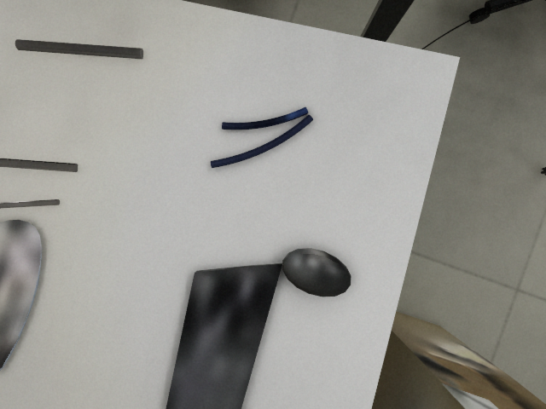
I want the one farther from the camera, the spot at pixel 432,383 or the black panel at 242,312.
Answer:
the spot at pixel 432,383
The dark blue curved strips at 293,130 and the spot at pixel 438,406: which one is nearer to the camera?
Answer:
the dark blue curved strips at 293,130
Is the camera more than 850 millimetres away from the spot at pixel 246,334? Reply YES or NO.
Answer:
NO
